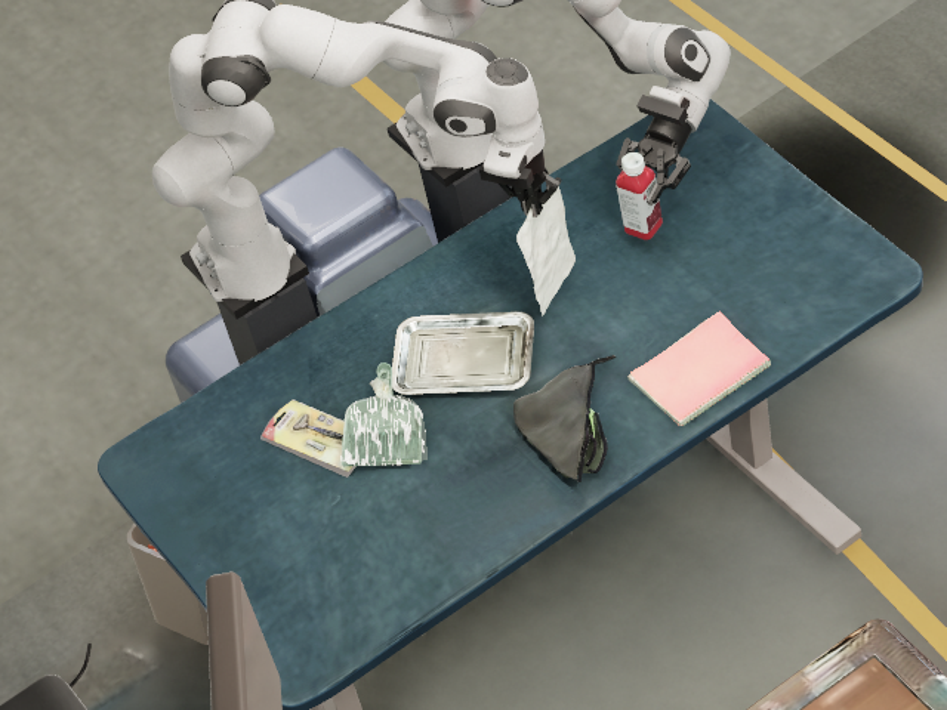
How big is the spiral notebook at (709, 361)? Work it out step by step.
Real span ≈ 21.5 cm
Edges: (652, 402), (745, 337)
Span in pixels = √((745 - 652)² + (402 - 337)²) = 113 px
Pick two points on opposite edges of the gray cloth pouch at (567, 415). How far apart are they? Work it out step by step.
Real span ≈ 15.5 cm
Edges: (513, 410), (599, 418)
Span in pixels = √((599 - 513)² + (418 - 410)²) = 86 px
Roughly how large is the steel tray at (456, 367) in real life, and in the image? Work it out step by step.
Real span ≈ 26.0 cm
Edges: (393, 356), (532, 349)
Span in pixels = √((532 - 393)² + (356 - 349)²) = 139 px
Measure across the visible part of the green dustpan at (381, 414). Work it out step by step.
Real span ≈ 13.9 cm
Edges: (345, 415), (421, 413)
Span in pixels = √((421 - 345)² + (415 - 413)²) = 76 px
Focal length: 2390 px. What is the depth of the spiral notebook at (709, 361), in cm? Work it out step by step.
Depth = focal length · real span / span in pixels = 2390 · 21.5 / 113 = 454.7 cm
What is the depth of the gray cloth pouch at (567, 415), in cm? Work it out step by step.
Depth = focal length · real span / span in pixels = 2390 · 15.5 / 86 = 430.8 cm
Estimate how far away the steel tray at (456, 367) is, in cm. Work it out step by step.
Depth = focal length · real span / span in pixels = 2390 · 26.0 / 139 = 447.1 cm
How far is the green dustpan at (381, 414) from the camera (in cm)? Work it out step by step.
Depth = focal length · real span / span in pixels = 2390 · 13.9 / 76 = 437.1 cm
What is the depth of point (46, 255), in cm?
587.4
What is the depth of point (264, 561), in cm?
420.2
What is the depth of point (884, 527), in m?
4.956
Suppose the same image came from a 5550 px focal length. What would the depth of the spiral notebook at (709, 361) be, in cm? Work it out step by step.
Depth = focal length · real span / span in pixels = 5550 · 21.5 / 113 = 1056.0 cm
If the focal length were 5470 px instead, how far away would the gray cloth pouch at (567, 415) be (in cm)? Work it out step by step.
Depth = focal length · real span / span in pixels = 5470 · 15.5 / 86 = 985.9 cm
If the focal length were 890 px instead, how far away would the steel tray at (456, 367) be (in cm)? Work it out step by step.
Depth = focal length · real span / span in pixels = 890 · 26.0 / 139 = 166.5 cm
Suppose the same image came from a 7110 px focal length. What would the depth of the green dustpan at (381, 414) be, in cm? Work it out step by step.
Depth = focal length · real span / span in pixels = 7110 · 13.9 / 76 = 1300.4 cm
